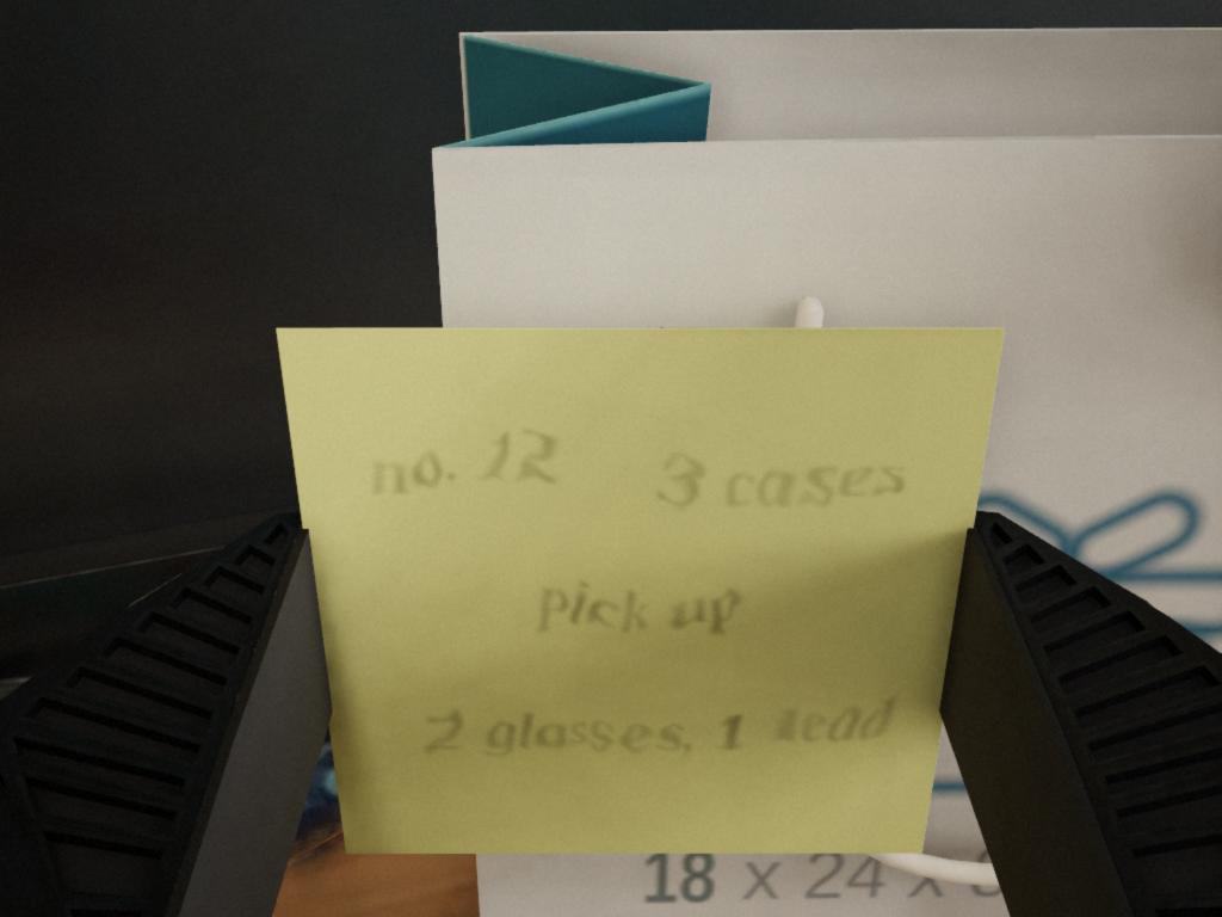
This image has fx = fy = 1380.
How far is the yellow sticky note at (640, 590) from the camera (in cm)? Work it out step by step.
Physical size ≈ 7.5 cm
Edge pixels: (316, 590), (958, 590)
Size in the image = 958 − 316 = 642 px
Distance = focal length × physical size / size in the image = 1380 × 7.5 / 642 = 16.1 cm
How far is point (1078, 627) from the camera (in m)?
0.14
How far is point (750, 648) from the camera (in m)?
0.17
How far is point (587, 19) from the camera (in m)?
0.36
